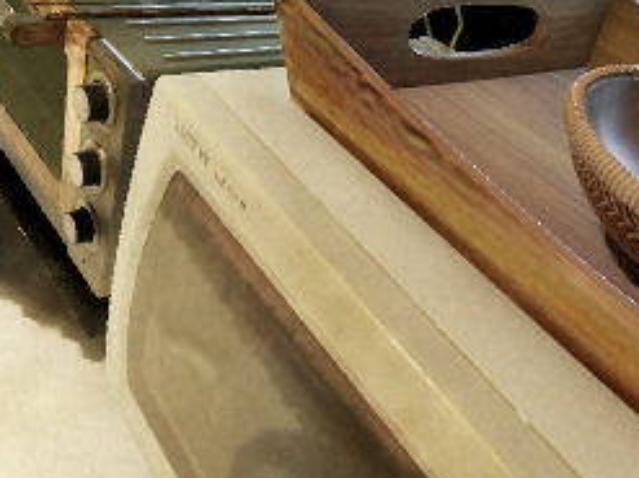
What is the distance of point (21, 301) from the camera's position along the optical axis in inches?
24.95

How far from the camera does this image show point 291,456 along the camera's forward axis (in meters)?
0.350

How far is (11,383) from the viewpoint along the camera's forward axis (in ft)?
1.852

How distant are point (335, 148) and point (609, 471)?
0.207m

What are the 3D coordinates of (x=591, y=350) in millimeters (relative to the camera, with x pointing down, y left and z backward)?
(45, -108, -297)

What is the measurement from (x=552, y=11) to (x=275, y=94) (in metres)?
0.250

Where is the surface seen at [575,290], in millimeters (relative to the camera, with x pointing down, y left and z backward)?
(20, -100, -289)

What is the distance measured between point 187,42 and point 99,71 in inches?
3.05

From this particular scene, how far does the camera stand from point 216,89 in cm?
40.6

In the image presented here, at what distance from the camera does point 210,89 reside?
0.406m

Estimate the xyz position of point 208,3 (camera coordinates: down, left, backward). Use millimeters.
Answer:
(-216, 103, -637)

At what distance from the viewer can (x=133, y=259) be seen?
0.457 meters

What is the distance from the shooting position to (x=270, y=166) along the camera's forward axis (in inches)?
14.08

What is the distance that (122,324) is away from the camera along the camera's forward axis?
0.493 m

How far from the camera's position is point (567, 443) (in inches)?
10.59

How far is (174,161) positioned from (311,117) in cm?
8.2
